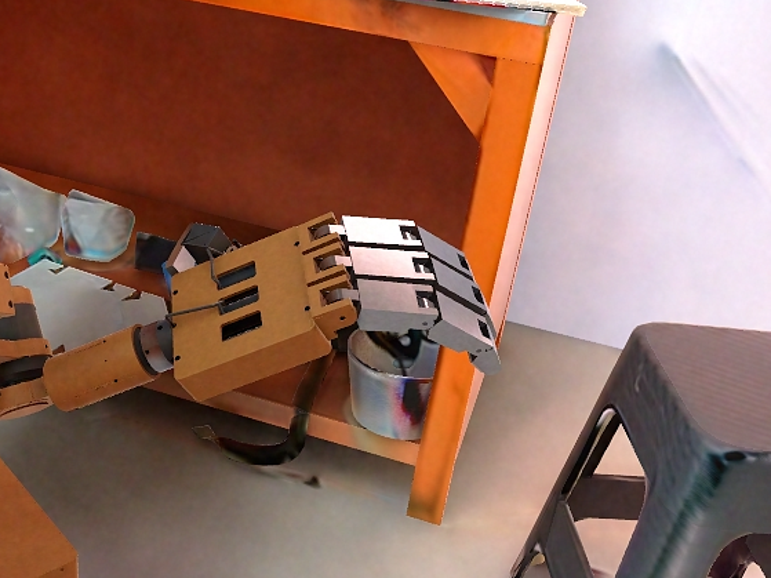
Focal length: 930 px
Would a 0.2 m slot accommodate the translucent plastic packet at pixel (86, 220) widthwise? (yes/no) Yes
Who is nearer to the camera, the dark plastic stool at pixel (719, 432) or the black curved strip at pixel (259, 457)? The dark plastic stool
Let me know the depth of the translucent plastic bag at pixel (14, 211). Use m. 1.90 m
